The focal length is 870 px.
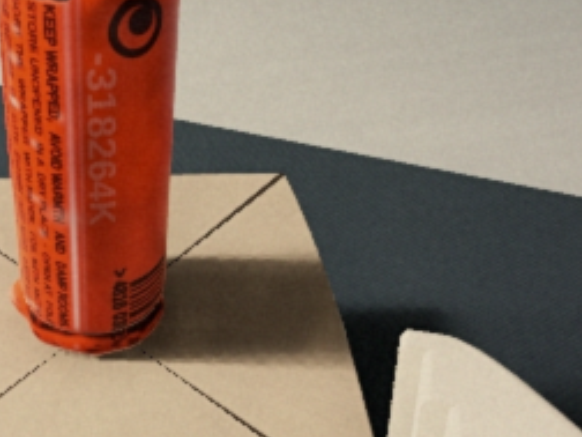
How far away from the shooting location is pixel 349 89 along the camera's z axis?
240 millimetres

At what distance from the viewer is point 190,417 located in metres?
0.11

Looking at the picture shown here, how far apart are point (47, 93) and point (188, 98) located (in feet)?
0.47

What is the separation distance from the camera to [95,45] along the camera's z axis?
3.27 inches

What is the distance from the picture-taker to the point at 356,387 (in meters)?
0.11

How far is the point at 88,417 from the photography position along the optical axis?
0.10m

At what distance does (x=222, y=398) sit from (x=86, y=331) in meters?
0.02

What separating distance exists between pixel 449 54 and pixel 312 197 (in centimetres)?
8.5

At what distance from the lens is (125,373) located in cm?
11.0

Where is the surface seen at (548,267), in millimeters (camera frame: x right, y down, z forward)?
(51, 10, 190)

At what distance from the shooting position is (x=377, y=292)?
0.18m

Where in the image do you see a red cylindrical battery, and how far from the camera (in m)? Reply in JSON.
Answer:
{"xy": [91, 40], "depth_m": 0.083}

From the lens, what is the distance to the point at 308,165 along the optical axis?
207mm

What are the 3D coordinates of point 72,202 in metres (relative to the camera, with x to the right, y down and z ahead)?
(-0.024, -0.002, 0.095)
